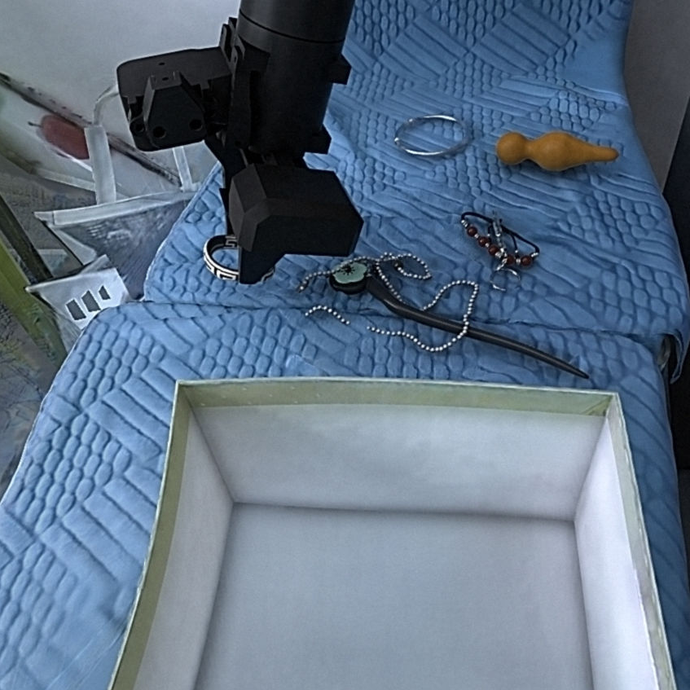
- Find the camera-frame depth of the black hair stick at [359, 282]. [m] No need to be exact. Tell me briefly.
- Approximately 0.46 m.
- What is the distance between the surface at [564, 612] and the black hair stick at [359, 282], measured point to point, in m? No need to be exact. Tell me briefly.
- I'd say 0.23 m.
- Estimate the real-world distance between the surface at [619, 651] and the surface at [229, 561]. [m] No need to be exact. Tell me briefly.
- 0.18 m
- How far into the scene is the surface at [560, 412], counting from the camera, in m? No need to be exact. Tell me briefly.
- 0.28 m from the camera.
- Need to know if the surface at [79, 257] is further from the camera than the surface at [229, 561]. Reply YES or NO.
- YES
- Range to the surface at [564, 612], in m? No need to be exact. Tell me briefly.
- The surface at [564, 612] sits about 0.32 m away.
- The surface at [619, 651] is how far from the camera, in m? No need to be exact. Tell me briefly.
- That's 0.26 m.
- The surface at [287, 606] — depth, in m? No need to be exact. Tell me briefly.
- Depth: 0.33 m.
